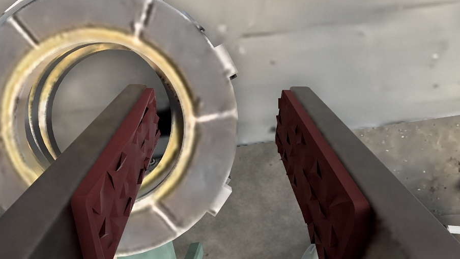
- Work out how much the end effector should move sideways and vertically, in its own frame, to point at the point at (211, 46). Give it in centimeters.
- Left 0.2 cm, then up 1.5 cm.
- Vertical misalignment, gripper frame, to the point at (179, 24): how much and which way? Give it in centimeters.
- Up 2.2 cm.
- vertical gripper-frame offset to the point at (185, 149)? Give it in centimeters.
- Down 1.9 cm.
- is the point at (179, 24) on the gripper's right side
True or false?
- False.
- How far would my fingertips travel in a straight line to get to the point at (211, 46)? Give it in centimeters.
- 2.6 cm.
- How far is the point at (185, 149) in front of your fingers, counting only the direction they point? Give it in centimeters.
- 0.9 cm.
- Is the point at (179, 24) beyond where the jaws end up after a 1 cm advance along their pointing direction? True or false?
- True.
